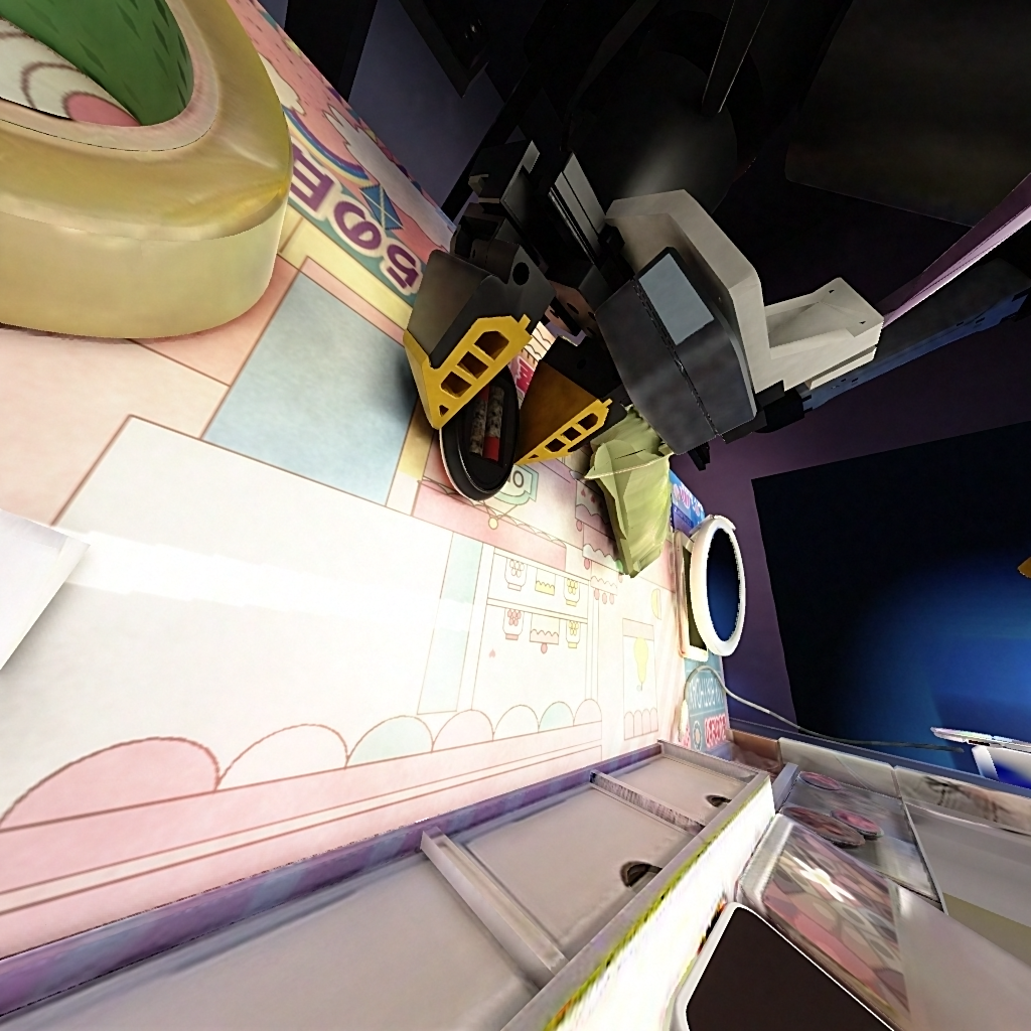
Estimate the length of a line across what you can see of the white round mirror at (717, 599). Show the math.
Actual size ~ 16.8 cm
Edge pixels: (716, 515), (718, 655)
Size in the image = sqrt((718 - 716)**2 + (655 - 515)**2) = 140 px
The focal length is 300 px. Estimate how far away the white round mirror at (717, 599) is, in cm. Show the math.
Distance from the camera = focal length * actual size / size in the image = 300 * 16.8 / 140 = 36.0 cm
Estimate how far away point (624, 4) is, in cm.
37.8
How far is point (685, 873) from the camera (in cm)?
11.2
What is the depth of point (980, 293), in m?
0.342
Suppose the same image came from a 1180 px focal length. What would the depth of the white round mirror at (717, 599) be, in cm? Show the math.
Distance from the camera = focal length * actual size / size in the image = 1180 * 16.8 / 140 = 141.6 cm
